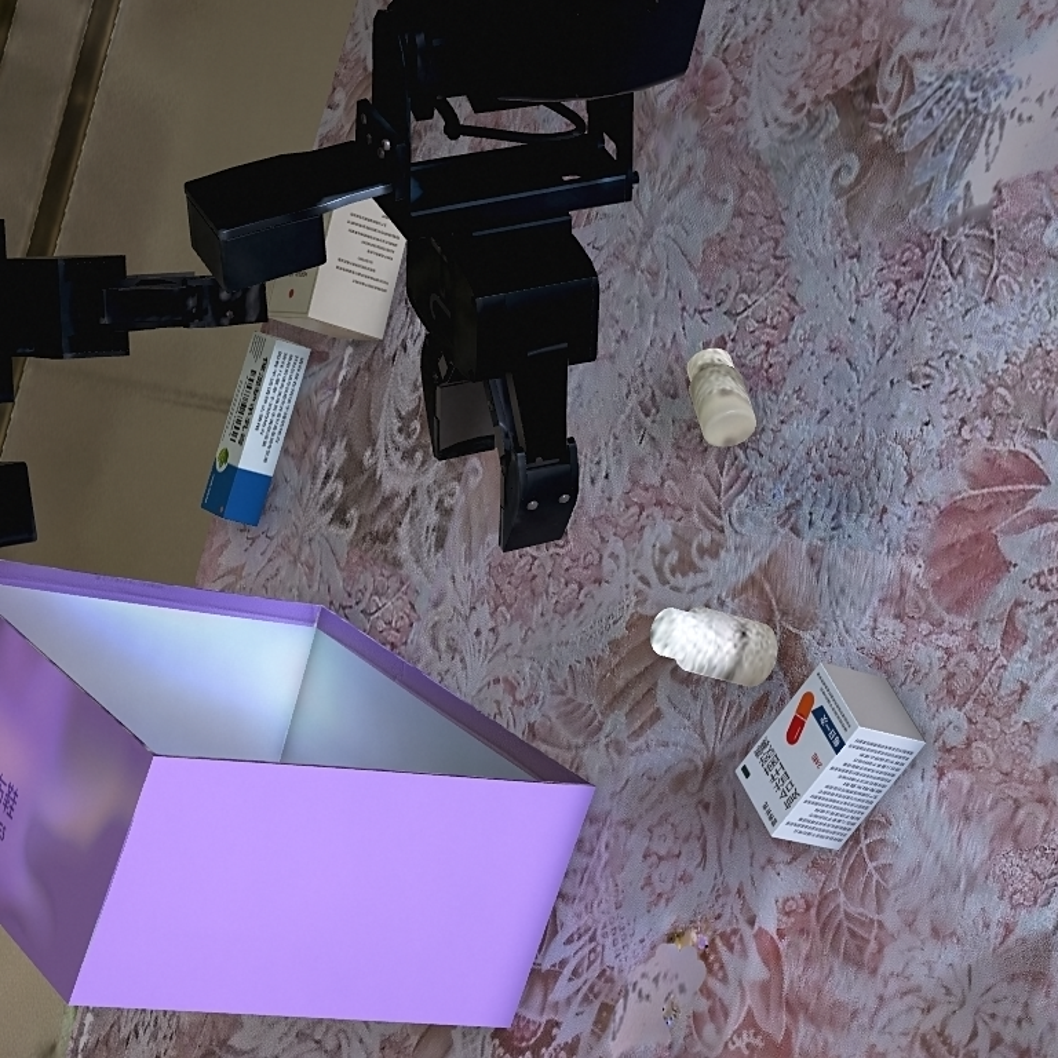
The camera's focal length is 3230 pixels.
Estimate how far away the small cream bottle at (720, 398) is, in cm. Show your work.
Actual size ≈ 4.8 cm
Opposite edges: (704, 350), (735, 444)
Apparent size = √((735 − 704)² + (444 − 350)²) = 99 px
Depth = focal length × actual size ÷ apparent size = 3230 × 4.8 ÷ 99 = 156.6 cm
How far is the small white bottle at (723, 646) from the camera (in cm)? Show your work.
Actual size ≈ 5.9 cm
Opposite edges: (651, 627), (775, 660)
Apparent size = √((775 − 651)² + (660 − 627)²) = 128 px
Depth = focal length × actual size ÷ apparent size = 3230 × 5.9 ÷ 128 = 148.9 cm
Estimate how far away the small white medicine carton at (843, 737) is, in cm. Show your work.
Actual size ≈ 8.4 cm
Opposite edges: (768, 830), (889, 682)
Apparent size = √((889 − 768)² + (830 − 682)²) = 191 px
Depth = focal length × actual size ÷ apparent size = 3230 × 8.4 ÷ 191 = 142.1 cm
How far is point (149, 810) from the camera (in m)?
1.435
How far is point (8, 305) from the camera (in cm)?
170.1
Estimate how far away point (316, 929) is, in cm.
150.0
